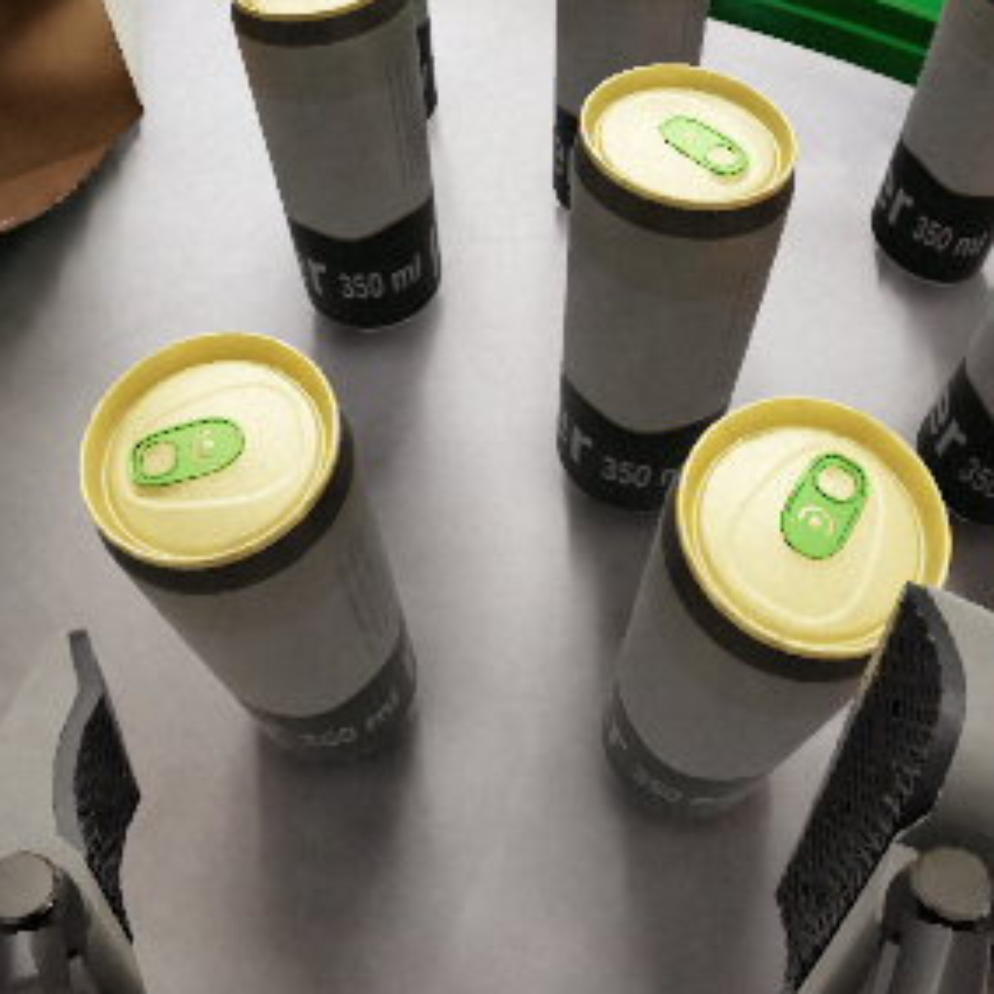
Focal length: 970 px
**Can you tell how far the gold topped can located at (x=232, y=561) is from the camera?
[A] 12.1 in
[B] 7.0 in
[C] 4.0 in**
B

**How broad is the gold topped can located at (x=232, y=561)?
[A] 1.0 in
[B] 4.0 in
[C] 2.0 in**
C

